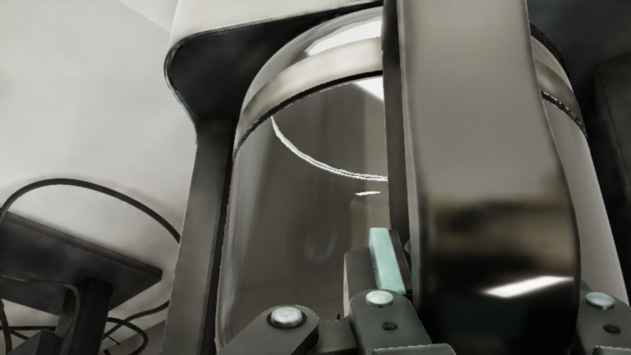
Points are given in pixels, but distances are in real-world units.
The segment joining the spot at (20, 238) and the spot at (129, 133) has a length of 10.3 in.
The estimated distance from the spot at (153, 1) to the spot at (526, 247) is 9.8 in.
The range from the camera to the spot at (20, 238) is 29.9 in.
Seen from the camera, of the spot at (101, 227) and the spot at (185, 47) the further one is the spot at (101, 227).
The camera is separated from the spot at (153, 1) by 12.0 in.
The distance from the camera to the spot at (43, 343) comes out to 21.4 in.
